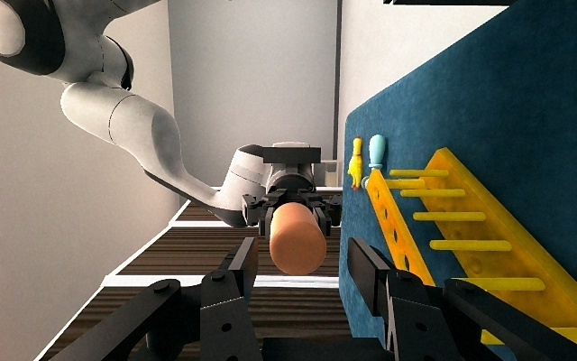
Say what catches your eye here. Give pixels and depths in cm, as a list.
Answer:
- light blue toy hammer (380,144): 41.9 cm
- peach cup (303,245): 12.8 cm
- yellow rubber chicken (357,173): 56.2 cm

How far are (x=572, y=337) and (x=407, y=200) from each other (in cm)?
23.2

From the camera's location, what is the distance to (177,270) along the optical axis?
3.079 feet

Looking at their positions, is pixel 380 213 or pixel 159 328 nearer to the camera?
pixel 159 328

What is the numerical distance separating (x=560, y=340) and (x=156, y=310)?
110 mm

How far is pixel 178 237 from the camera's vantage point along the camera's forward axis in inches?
47.89

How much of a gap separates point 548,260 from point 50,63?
63.6 centimetres

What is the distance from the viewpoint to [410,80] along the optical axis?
339 millimetres

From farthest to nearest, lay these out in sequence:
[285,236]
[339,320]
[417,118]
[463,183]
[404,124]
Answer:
1. [339,320]
2. [404,124]
3. [417,118]
4. [463,183]
5. [285,236]

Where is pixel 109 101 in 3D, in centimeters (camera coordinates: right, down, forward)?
(-31.6, -13.9, 35.2)

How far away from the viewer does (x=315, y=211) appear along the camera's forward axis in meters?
0.191

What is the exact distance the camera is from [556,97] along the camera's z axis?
156 millimetres

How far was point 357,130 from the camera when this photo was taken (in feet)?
1.984

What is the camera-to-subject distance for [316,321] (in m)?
0.730

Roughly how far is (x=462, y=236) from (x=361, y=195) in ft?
1.120

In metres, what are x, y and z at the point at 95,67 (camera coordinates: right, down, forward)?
(-0.352, -0.206, 0.363)

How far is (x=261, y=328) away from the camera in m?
0.710

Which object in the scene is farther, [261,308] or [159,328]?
[261,308]
